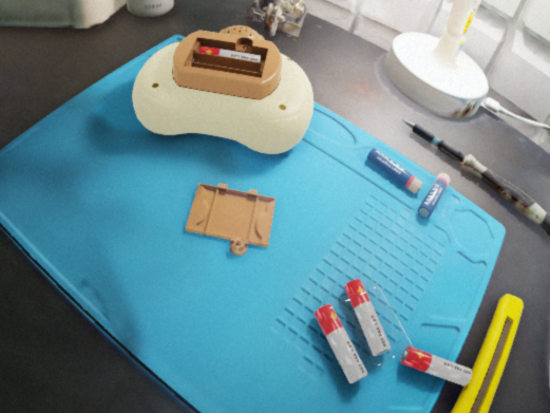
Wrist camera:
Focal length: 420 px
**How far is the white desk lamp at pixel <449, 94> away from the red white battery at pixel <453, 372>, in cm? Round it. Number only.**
23

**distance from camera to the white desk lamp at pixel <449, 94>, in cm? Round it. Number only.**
34

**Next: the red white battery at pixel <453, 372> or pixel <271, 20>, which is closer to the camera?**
red white battery at pixel <453, 372>

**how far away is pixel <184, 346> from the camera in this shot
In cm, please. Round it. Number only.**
20

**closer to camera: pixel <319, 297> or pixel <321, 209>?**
pixel <319, 297>

